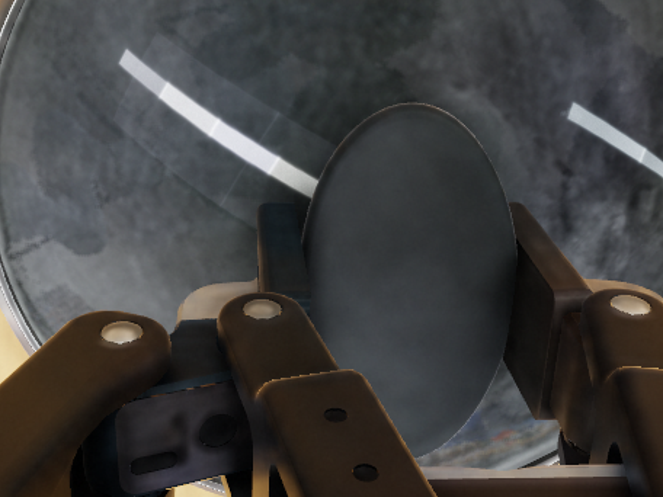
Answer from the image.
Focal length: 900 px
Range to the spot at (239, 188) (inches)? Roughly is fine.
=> The camera is 7 in from the spot at (239, 188).
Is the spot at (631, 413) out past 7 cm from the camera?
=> Yes
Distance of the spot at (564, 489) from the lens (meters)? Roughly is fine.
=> It's roughly 0.09 m from the lens.
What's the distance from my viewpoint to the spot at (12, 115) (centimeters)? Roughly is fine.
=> The spot at (12, 115) sits about 17 cm away.
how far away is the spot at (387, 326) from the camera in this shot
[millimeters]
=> Approximately 151 mm.
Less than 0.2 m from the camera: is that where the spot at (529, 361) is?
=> Yes
